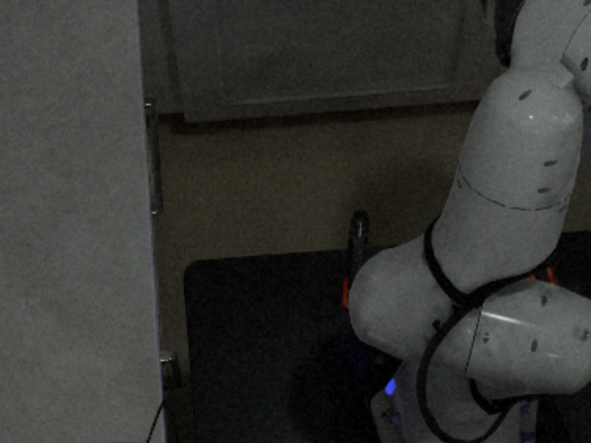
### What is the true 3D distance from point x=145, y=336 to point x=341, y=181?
1.08 meters

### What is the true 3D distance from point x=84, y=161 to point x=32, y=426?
0.30 meters

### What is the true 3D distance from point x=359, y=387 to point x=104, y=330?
0.33 meters

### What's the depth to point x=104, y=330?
2.68 meters

